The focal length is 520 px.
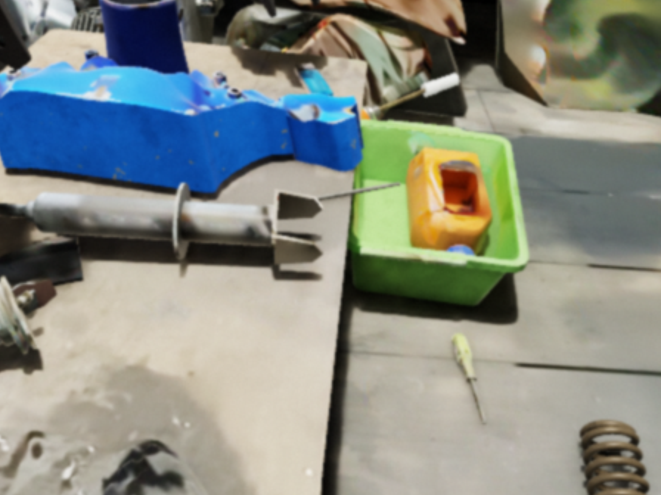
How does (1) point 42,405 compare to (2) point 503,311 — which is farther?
(2) point 503,311

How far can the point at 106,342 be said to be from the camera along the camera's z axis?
330 mm

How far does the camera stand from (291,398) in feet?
1.033

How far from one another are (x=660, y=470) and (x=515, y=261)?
9.86 inches

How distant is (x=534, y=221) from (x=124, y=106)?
629 millimetres

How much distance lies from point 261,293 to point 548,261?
1.692 ft

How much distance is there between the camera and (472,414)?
55.6 centimetres

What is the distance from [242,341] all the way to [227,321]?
1.9 cm

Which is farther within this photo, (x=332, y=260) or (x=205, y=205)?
(x=332, y=260)

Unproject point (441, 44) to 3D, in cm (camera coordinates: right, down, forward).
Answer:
(19.6, -35.8, 92.0)

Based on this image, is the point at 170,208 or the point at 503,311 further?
the point at 503,311

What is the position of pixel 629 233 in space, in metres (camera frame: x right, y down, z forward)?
(0.457, -0.021, 0.807)

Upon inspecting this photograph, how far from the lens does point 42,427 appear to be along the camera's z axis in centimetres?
28.6

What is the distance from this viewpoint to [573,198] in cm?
86.0

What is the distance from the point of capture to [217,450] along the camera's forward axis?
0.943 ft

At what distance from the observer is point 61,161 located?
1.426 feet

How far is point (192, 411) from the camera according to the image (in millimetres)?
302
